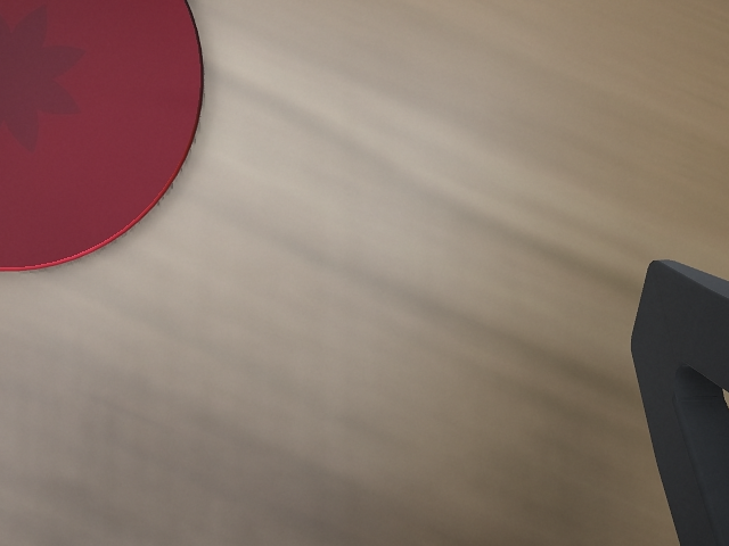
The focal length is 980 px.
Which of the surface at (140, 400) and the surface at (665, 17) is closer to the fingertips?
The surface at (140, 400).

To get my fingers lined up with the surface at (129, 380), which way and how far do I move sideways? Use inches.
1.3 in to the left.

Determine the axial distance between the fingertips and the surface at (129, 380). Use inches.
Approximately 2.8 in.

